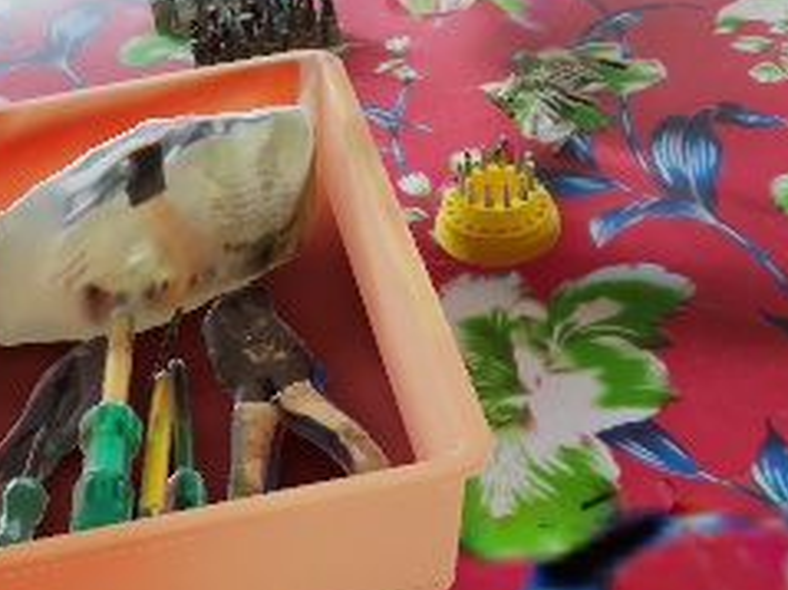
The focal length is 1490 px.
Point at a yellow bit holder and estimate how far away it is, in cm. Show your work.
Pixel: (479, 202)
Opposite edges: (442, 206), (553, 206)
Size in pixels = 553 - 442 = 111 px
Real size: about 5.0 cm
Distance = focal length * real size / size in pixels = 1490 * 5.0 / 111 = 67.1 cm
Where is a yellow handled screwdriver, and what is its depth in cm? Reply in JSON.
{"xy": [153, 466], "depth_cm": 54.6}
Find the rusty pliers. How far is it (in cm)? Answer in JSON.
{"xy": [268, 374], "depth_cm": 57.2}
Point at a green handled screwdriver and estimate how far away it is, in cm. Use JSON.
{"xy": [103, 486], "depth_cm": 52.5}
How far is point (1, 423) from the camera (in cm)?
59.1
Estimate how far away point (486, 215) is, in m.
0.658
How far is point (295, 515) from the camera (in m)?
0.454
